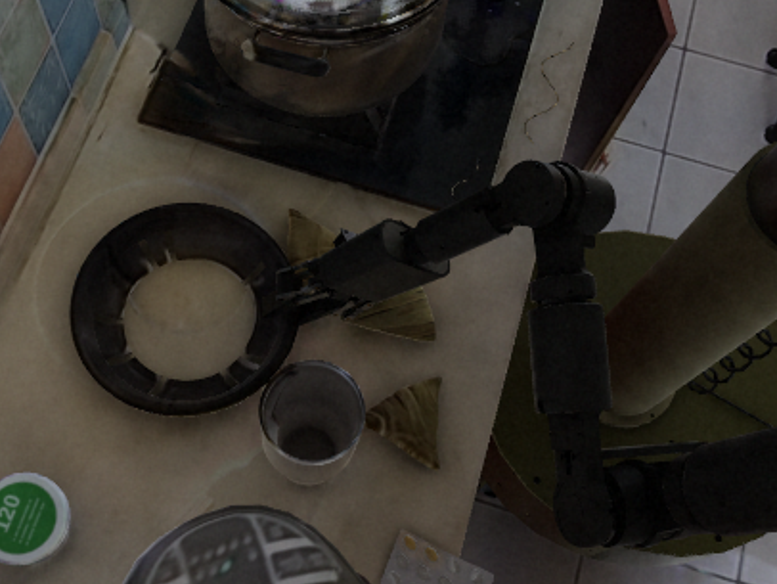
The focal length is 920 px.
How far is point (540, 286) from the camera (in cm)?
80.8
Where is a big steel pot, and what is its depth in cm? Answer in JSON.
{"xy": [312, 85], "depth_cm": 103.8}
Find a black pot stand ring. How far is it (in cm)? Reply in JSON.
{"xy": [119, 265], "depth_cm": 108.2}
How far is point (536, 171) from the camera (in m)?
0.794
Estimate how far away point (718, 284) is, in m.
1.080
